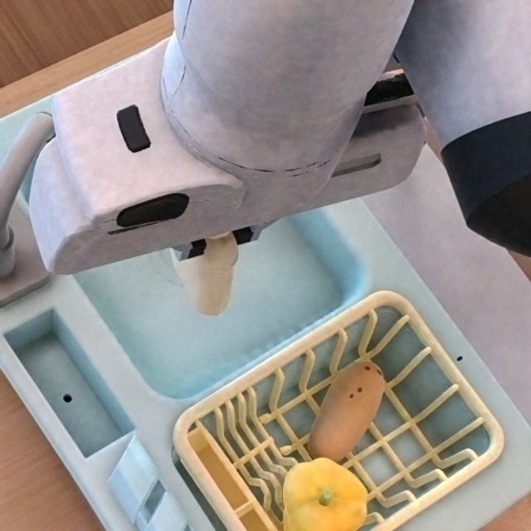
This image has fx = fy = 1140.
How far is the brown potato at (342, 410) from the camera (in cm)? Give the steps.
True span ~ 3.4 cm
Opposite edges: (323, 400), (369, 424)
Span in pixels = sqrt((369 - 323)**2 + (424 - 400)**2) = 52 px
Distance from the camera = focal length * true span / span in pixels = 1140 * 3.4 / 52 = 74.5 cm
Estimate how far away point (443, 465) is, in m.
0.763
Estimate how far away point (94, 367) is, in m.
0.707
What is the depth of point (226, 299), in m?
0.671
